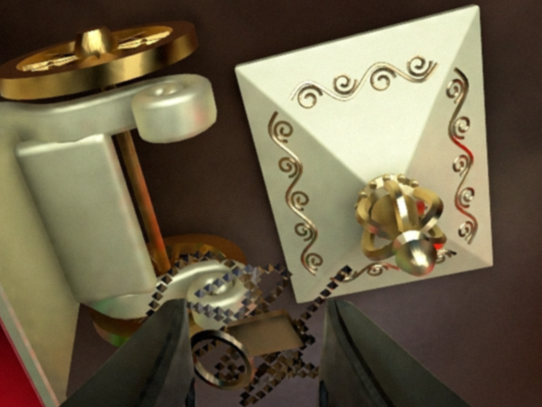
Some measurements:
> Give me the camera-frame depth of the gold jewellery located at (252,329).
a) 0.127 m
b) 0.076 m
b
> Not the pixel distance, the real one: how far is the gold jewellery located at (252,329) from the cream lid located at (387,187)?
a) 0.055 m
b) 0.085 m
b
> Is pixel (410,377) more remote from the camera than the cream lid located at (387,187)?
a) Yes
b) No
b
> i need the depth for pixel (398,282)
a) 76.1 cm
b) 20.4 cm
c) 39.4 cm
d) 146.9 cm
b
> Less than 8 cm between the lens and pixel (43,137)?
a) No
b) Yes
a
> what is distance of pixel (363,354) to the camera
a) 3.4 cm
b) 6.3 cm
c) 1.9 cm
b
